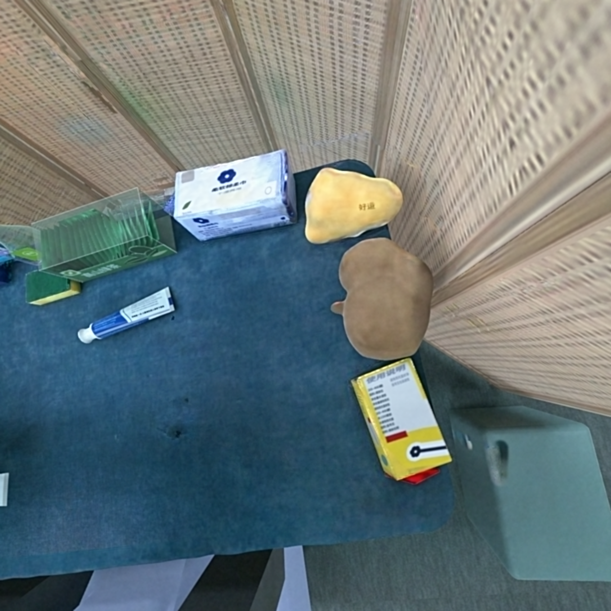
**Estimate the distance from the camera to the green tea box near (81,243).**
531 millimetres

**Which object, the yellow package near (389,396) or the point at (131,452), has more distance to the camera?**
the point at (131,452)

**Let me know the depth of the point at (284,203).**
496 millimetres

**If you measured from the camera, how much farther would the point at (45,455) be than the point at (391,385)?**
118 millimetres

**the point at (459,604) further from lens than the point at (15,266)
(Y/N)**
Y

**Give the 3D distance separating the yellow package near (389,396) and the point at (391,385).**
17 millimetres

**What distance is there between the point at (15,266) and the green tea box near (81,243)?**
309 millimetres

